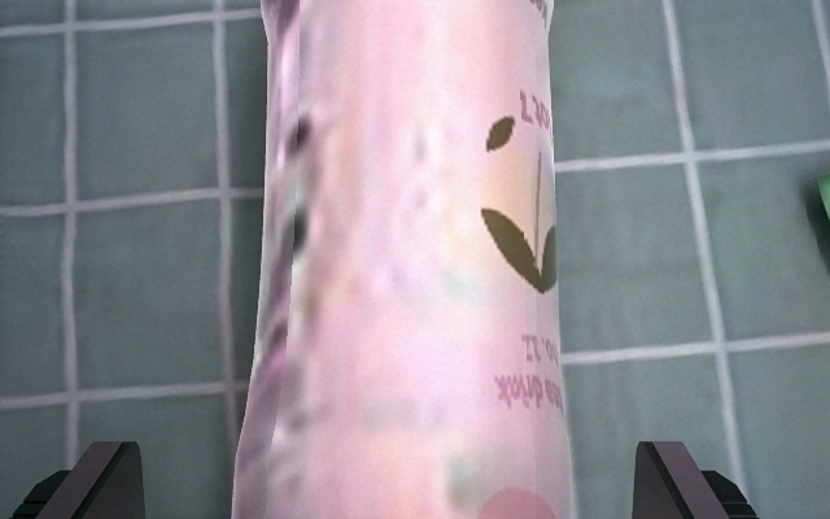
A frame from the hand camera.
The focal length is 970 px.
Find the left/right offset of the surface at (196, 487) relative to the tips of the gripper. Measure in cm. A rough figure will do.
left by 5
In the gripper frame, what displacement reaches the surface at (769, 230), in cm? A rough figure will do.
right by 9 / up by 3 / forward by 7
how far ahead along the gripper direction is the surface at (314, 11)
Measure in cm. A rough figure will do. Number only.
3
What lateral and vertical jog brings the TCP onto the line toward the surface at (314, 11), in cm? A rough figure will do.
left by 1 / up by 8
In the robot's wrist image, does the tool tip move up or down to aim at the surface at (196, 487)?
down
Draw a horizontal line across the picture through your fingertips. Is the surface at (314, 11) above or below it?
above
